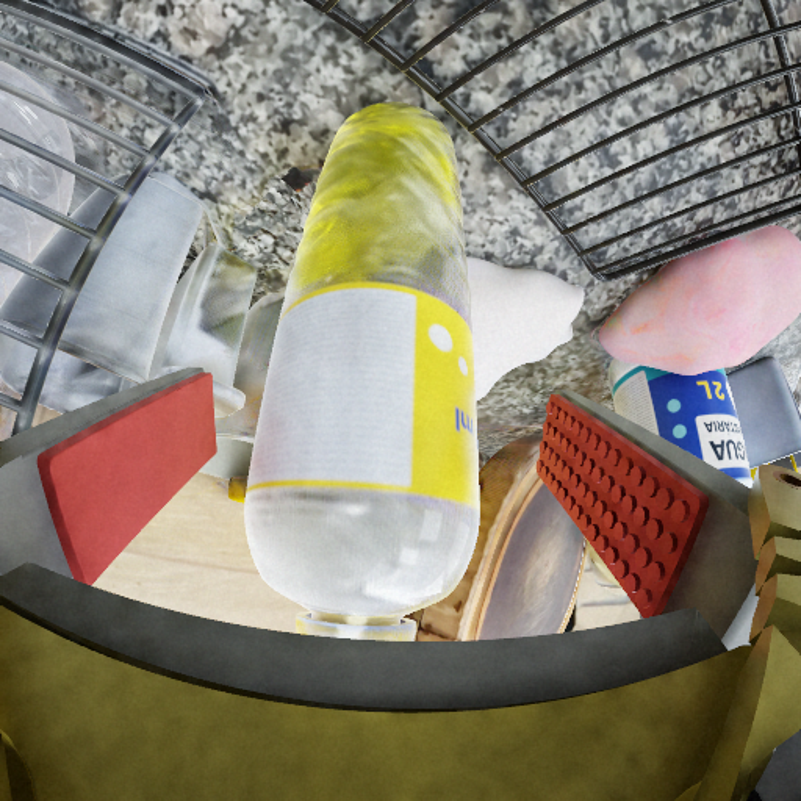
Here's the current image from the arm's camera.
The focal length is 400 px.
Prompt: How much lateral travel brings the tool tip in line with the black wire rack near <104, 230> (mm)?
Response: 94 to the left

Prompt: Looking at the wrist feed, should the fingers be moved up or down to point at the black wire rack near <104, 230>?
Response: up

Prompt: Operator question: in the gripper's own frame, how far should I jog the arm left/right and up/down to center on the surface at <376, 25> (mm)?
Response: 2 to the left, 139 up

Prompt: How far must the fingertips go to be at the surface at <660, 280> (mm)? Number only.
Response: 225

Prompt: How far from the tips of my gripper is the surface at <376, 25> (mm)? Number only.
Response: 143

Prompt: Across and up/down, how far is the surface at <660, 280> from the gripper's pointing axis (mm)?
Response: 181 to the right, 51 up

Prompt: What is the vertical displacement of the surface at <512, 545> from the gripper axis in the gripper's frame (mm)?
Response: 202 down

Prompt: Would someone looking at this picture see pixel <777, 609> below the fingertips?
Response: yes

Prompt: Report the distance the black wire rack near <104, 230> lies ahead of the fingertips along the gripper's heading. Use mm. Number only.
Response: 12

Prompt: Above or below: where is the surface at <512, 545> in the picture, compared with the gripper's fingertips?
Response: below

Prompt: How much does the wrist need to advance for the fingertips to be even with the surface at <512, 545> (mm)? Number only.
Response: 210

